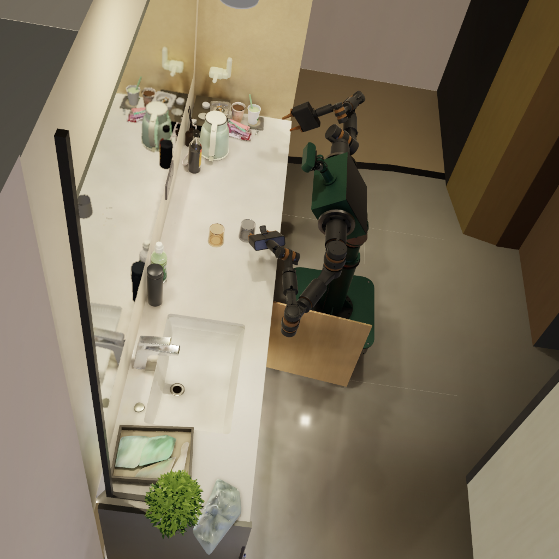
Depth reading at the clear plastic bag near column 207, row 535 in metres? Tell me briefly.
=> 2.41 m, roughly.
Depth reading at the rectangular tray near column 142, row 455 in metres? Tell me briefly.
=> 2.55 m, roughly.
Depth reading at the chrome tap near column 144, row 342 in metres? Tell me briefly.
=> 2.65 m, roughly.
